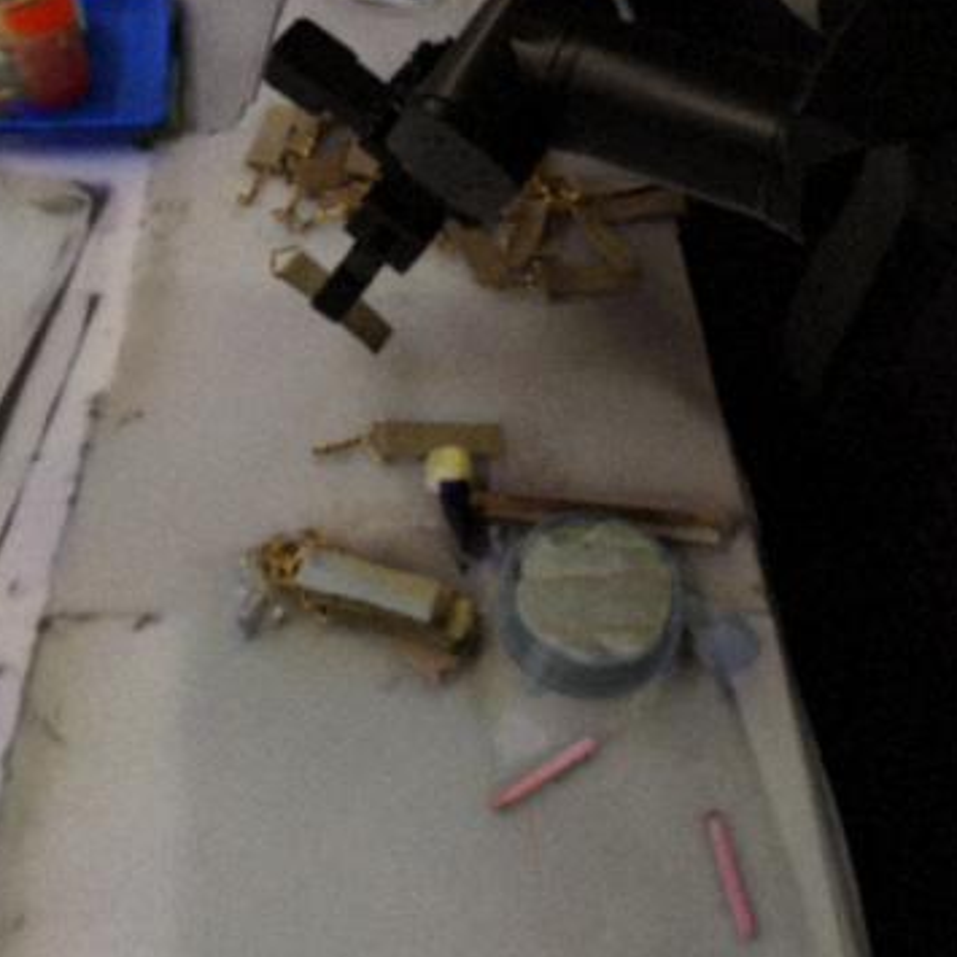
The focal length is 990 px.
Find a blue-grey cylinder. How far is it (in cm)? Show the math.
Location: (621, 621)
Edge pixels: (611, 515), (634, 689)
Size in pixels = √((634 − 611)² + (689 − 515)²) = 176 px
Real size ≈ 13.5 cm
Distance = focal length × real size / size in pixels = 990 × 13.5 / 176 = 75.9 cm
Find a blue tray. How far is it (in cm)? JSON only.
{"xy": [122, 25], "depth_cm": 115.8}
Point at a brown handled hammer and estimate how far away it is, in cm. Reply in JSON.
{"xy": [688, 529], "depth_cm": 82.4}
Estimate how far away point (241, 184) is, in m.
1.03
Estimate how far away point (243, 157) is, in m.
1.05
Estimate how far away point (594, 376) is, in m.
0.94
